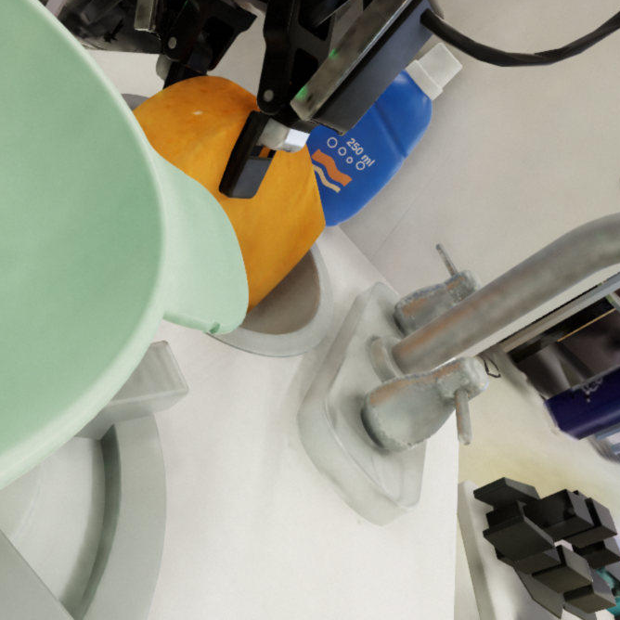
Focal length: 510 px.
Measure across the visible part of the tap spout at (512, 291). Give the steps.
True size ~ 2.0 cm
Edges: (502, 274), (525, 314)
Size in the image = sqrt((525 - 502)**2 + (314 - 274)**2) = 46 px
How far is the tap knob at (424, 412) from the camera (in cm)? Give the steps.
True size ~ 4.4 cm
Edges: (365, 431), (474, 397)
Size in the image = sqrt((474 - 365)**2 + (431 - 397)**2) = 114 px
Depth = focal length * true size / size in the image = 510 * 4.4 / 114 = 19.7 cm
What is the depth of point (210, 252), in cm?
9.4
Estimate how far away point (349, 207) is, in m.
0.328
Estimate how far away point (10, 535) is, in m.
0.100
